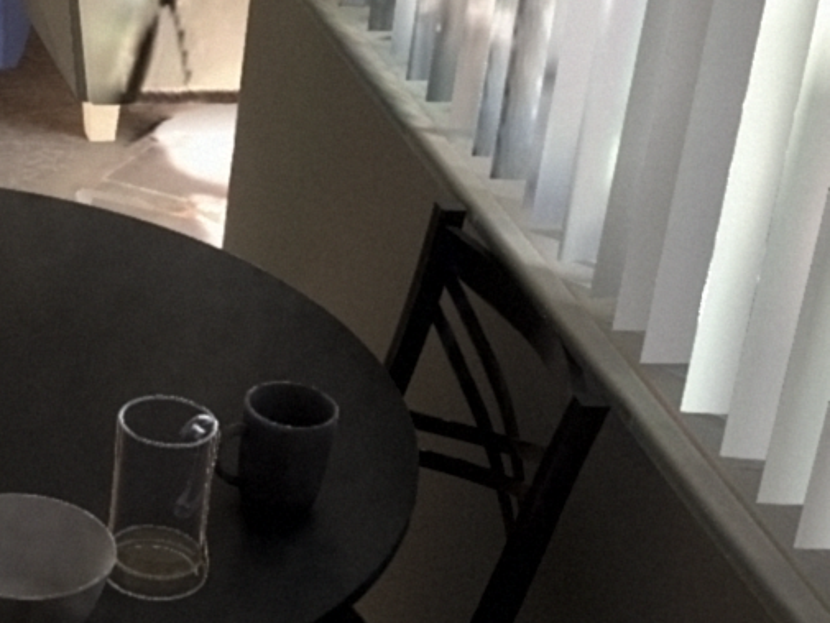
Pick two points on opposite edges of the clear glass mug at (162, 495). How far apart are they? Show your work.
Actual size: about 17.8 cm
Opposite edges: (153, 599), (171, 396)
Size in the image = sqrt((171 - 153)^2 + (599 - 396)^2) = 204 px
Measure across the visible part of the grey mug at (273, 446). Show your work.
Actual size: about 12.6 cm
Opposite edges: (257, 512), (290, 383)
Size in the image = sqrt((290 - 257)^2 + (512 - 383)^2) = 133 px
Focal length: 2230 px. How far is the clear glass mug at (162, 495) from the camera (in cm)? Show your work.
Depth = focal length * actual size / size in the image = 2230 * 17.8 / 204 = 194.6 cm
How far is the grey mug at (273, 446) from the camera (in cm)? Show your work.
Depth = focal length * actual size / size in the image = 2230 * 12.6 / 133 = 211.3 cm
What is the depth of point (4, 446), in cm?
215.0
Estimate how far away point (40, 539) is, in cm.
194.0
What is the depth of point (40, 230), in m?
2.578
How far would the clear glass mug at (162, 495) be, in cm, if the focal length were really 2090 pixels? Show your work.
Depth = focal length * actual size / size in the image = 2090 * 17.8 / 204 = 182.4 cm
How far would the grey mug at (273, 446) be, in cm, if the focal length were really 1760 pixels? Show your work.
Depth = focal length * actual size / size in the image = 1760 * 12.6 / 133 = 166.7 cm
